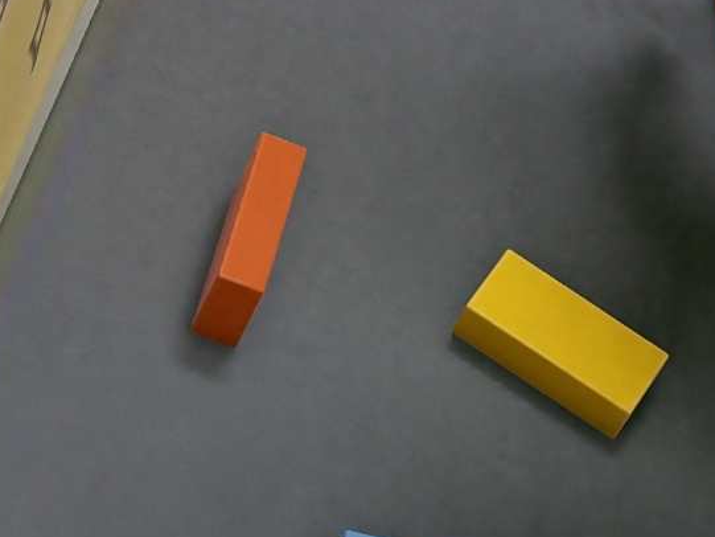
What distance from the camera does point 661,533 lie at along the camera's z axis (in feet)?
3.696

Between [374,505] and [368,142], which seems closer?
[374,505]

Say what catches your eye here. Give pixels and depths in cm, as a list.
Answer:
- red-orange block (246, 259): 110.1 cm
- golden yellow block (583, 378): 113.3 cm

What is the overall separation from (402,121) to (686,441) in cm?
13.3

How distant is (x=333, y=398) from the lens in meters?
1.118

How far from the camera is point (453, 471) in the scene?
1116 millimetres

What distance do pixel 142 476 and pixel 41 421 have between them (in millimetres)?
32

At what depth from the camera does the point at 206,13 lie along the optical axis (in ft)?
3.906

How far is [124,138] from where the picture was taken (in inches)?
45.31

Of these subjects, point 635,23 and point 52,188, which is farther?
point 635,23

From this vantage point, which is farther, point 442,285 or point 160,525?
point 442,285

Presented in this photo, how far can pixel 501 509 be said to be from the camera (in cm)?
111.3

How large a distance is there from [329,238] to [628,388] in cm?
9.9

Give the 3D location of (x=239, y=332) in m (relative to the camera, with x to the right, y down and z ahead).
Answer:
(-0.034, 0.018, 1.111)

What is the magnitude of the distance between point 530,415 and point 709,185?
119mm

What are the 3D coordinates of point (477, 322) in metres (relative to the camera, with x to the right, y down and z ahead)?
(0.035, 0.016, 1.137)

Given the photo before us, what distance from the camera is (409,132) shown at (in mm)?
1188

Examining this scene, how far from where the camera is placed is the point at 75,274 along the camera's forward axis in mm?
1115
